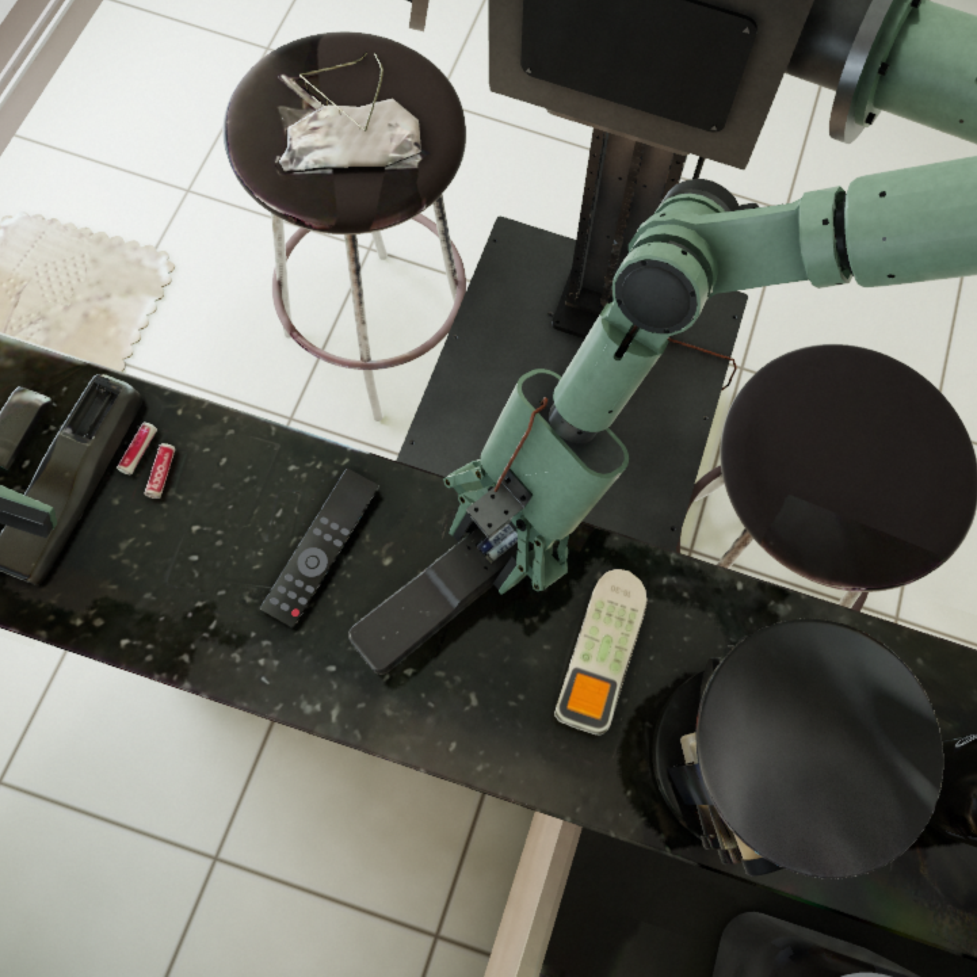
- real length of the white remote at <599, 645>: 146 millimetres
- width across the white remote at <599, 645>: 48 millimetres
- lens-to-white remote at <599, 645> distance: 829 millimetres
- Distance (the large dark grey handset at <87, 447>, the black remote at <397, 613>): 334 millimetres
